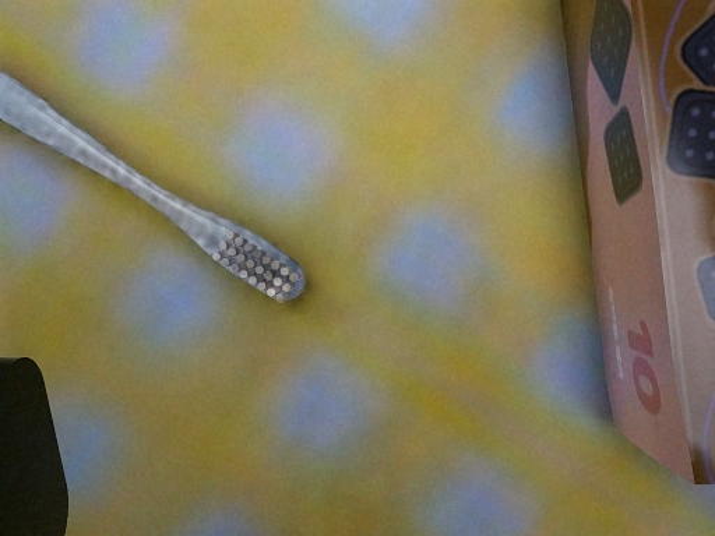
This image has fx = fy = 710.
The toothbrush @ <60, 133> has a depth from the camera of 20.5 centimeters.
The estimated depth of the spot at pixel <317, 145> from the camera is 20.9 centimeters.
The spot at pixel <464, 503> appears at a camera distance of 21.3 centimeters.
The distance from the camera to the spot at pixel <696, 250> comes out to 15.6 centimeters.
